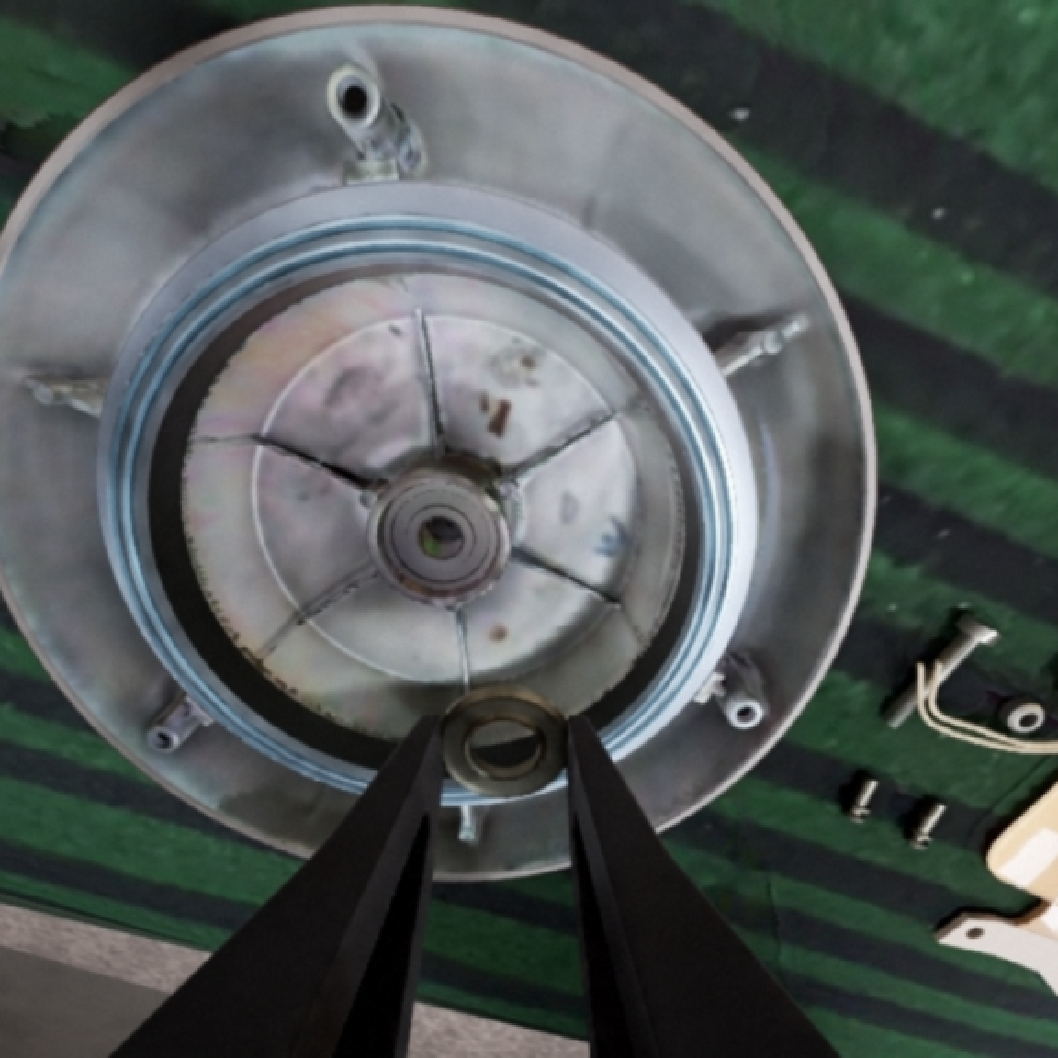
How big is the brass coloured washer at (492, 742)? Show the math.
Physical size: about 2.3 cm
Edges: (441, 742), (567, 742)
Apparent size = 567 - 441 = 126 px
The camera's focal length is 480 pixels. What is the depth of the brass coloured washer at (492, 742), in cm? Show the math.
Depth = focal length * physical size / apparent size = 480 * 2.3 / 126 = 8.8 cm
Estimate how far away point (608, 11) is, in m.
0.111
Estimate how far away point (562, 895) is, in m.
0.208
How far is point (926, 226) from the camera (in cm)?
12.4
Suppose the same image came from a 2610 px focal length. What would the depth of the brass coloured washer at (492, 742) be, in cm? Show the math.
Depth = focal length * physical size / apparent size = 2610 * 2.3 / 126 = 47.6 cm
